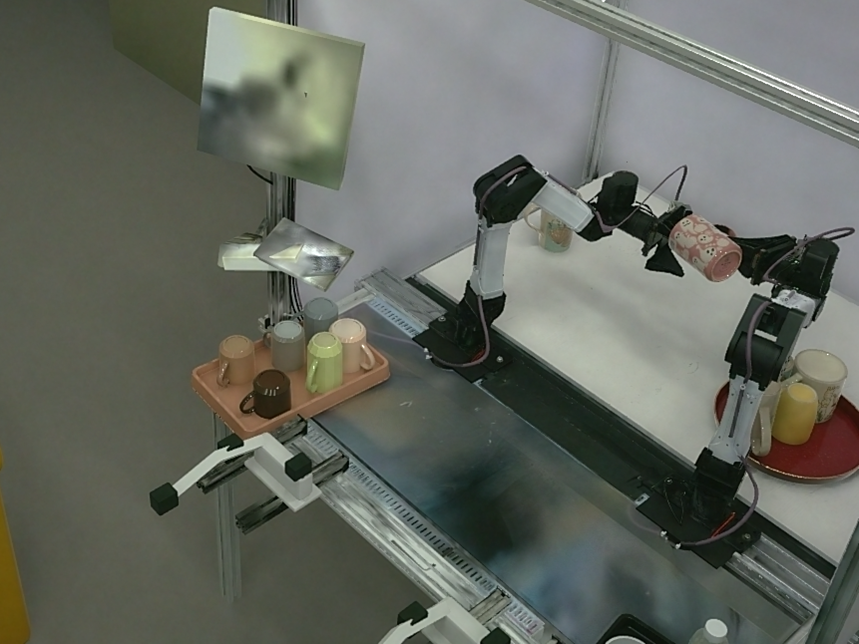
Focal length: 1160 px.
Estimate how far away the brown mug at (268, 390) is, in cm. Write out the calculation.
Physical span ~ 9.8 cm
Edges: (262, 417), (274, 369)
Span in pixels = sqrt((274 - 262)**2 + (417 - 369)**2) = 49 px
Distance from the camera = focal length * physical span / span in pixels = 1160 * 9.8 / 49 = 232.0 cm
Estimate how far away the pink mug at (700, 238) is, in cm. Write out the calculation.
Physical span ~ 14.1 cm
Edges: (679, 221), (737, 269)
Span in pixels = sqrt((737 - 679)**2 + (269 - 221)**2) = 75 px
Distance from the camera = focal length * physical span / span in pixels = 1160 * 14.1 / 75 = 218.1 cm
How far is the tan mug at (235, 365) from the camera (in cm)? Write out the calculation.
Physical span ~ 10.3 cm
Edges: (235, 334), (235, 385)
Span in pixels = 385 - 334 = 51 px
Distance from the camera = focal length * physical span / span in pixels = 1160 * 10.3 / 51 = 234.3 cm
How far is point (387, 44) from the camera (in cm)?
236.1
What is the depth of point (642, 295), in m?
2.65
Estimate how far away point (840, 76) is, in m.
2.48
